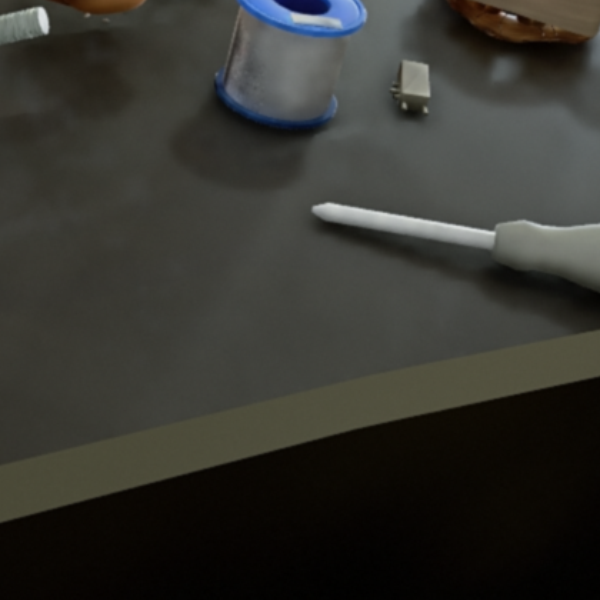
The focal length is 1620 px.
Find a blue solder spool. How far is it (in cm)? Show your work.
Pixel: (283, 77)
Edges: (233, 35), (342, 62)
Size in pixels = sqrt((342 - 233)^2 + (62 - 35)^2) = 112 px
True size: about 4.1 cm
Depth = focal length * true size / size in pixels = 1620 * 4.1 / 112 = 59.3 cm
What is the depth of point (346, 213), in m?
0.545
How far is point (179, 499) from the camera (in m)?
0.498
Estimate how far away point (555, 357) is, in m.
0.525
